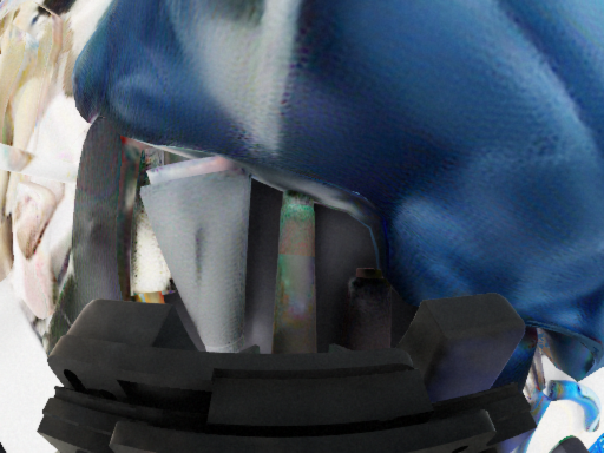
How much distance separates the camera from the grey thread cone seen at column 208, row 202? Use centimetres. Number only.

13.9

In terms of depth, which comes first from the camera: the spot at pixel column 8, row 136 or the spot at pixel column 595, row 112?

spot at pixel column 595, row 112

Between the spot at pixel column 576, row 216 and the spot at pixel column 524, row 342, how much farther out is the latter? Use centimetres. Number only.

2.4

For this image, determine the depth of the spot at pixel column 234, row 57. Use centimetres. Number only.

9.1

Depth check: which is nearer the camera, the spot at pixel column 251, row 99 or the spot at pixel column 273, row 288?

spot at pixel column 251, row 99

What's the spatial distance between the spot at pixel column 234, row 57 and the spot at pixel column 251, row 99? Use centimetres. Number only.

1.8

